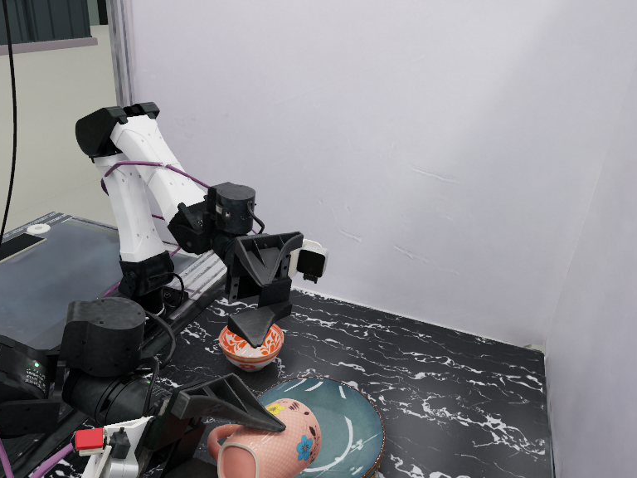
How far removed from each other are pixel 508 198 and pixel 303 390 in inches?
21.57

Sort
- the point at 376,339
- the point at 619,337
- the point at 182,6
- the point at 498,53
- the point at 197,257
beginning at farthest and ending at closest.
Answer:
the point at 197,257 → the point at 182,6 → the point at 376,339 → the point at 498,53 → the point at 619,337

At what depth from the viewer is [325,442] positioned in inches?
29.82

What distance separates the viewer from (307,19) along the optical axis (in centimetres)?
103.0

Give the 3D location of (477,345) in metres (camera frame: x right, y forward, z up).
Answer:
(0.327, 1.048, -0.219)

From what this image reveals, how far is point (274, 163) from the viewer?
3.861ft

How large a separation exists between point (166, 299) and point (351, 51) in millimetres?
633

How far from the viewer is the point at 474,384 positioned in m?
0.943

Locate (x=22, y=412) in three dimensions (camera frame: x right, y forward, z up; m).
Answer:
(-0.265, 0.480, -0.156)

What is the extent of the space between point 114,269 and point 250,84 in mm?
523

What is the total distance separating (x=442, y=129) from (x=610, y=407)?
23.62 inches

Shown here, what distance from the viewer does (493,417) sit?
872 millimetres

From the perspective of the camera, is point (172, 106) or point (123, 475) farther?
point (172, 106)

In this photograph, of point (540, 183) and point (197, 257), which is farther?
point (197, 257)

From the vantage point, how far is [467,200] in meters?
1.049

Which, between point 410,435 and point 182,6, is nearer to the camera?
point 410,435

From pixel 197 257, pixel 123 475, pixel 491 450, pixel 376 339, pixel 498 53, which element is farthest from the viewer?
pixel 197 257

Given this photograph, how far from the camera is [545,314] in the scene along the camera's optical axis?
107.3cm

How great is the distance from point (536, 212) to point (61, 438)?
91.0 cm

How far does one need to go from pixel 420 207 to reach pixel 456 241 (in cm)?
10.5

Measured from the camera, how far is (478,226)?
3.476 ft

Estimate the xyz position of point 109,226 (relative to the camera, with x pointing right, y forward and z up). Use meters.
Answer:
(-0.556, 1.413, 0.034)

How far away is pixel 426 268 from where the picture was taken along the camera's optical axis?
113.9cm
